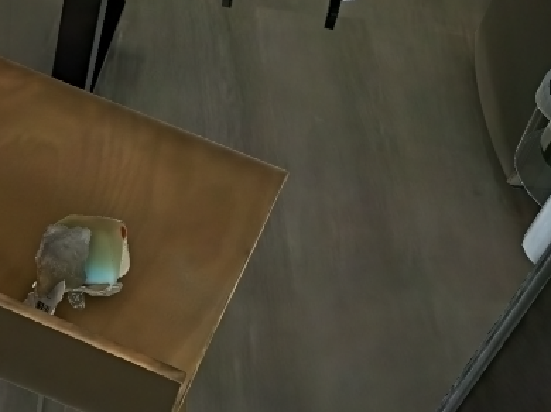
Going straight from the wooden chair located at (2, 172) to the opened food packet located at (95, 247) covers 0.5 feet.
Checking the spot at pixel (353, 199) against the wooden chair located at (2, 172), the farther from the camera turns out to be the spot at pixel (353, 199).
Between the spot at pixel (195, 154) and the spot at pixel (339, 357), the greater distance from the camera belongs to the spot at pixel (339, 357).
